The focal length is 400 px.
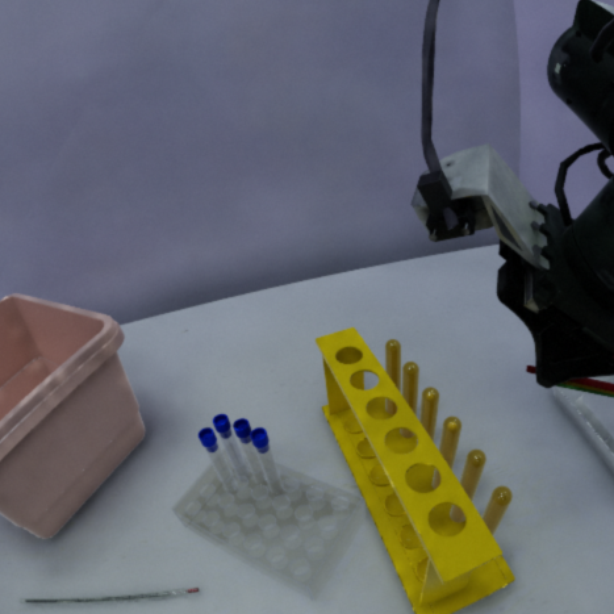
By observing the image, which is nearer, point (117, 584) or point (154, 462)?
point (117, 584)

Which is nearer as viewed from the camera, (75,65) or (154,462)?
(154,462)

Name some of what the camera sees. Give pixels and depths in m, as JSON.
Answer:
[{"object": "clear tube holder", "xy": [267, 534], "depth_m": 0.259}, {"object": "glass thermometer", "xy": [174, 590], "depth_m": 0.244}, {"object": "pink plastic bin", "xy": [12, 392], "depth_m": 0.454}, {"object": "yellow test tube rack", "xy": [399, 475], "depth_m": 0.226}]

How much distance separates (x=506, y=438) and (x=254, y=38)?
1.891 feet

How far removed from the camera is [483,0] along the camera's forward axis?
487 millimetres

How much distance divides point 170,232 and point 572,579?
0.652 metres

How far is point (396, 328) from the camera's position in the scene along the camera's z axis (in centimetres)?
50.5

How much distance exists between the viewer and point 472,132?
0.602 metres

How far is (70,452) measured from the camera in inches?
11.73

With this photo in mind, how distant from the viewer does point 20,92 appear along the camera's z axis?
430 millimetres

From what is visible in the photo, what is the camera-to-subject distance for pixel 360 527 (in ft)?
0.940

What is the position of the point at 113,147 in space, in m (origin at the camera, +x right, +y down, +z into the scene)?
(-0.273, -0.241, 0.515)

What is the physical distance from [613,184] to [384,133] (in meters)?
0.480

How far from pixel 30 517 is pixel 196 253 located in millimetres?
458

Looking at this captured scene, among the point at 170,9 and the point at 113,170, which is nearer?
the point at 170,9

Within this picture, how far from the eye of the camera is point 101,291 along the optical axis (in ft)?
2.032

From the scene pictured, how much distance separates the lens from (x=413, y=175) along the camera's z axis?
627mm

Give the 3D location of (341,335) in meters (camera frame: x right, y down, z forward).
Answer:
(0.030, 0.025, 0.350)
